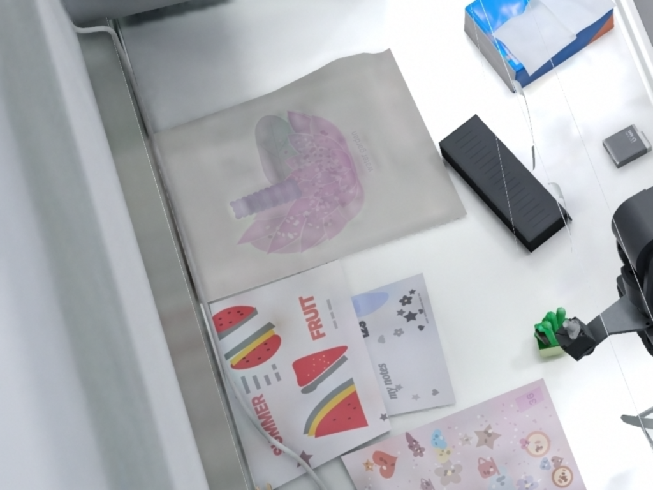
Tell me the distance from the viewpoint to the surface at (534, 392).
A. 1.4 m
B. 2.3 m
B.
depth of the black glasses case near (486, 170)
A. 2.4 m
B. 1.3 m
A.
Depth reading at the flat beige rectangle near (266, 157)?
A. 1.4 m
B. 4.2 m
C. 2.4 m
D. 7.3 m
C.
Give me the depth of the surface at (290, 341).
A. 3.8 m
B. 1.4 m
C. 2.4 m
C.
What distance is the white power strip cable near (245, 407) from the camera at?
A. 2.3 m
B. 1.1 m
A.
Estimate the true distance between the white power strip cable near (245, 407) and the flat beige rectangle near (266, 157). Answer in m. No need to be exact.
0.3 m
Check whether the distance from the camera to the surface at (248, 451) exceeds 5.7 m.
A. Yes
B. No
B.
